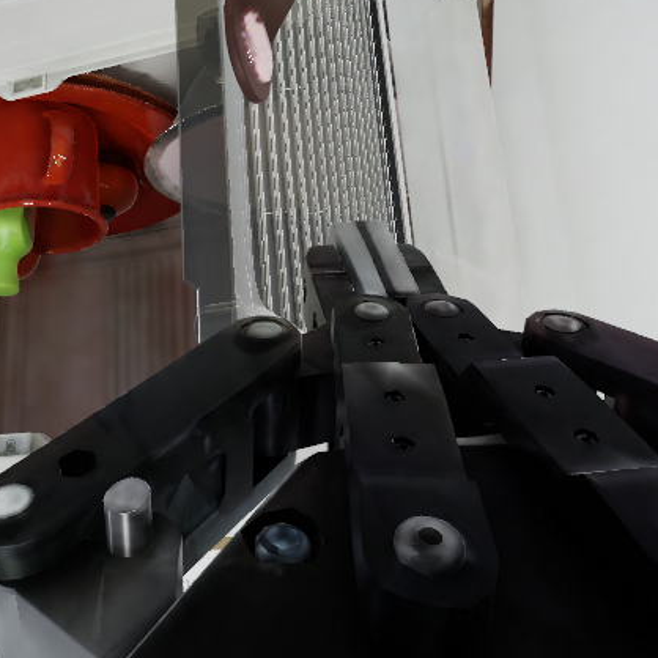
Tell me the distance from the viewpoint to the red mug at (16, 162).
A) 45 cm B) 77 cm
A)
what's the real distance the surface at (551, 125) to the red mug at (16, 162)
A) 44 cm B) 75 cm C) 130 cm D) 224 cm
A)
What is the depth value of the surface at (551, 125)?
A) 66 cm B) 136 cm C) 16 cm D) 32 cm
A)
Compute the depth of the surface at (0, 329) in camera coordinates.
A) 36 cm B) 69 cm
B)
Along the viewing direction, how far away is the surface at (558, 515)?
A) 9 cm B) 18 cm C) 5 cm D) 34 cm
A)
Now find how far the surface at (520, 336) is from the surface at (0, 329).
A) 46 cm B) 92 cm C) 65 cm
C)
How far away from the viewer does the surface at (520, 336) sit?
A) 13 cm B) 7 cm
A)
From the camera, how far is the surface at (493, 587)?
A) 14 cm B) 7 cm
B)
